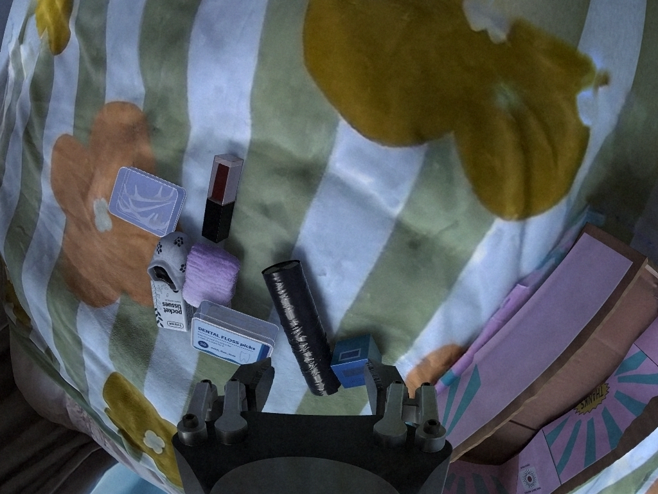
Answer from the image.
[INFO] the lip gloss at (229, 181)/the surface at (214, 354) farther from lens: surface at (214, 354)
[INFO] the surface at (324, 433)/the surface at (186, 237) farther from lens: surface at (186, 237)
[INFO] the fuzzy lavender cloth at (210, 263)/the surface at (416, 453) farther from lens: fuzzy lavender cloth at (210, 263)
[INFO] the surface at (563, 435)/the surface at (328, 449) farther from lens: surface at (563, 435)
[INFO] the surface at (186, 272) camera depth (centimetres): 29.6
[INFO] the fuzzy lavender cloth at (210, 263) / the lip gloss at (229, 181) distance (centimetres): 8.1
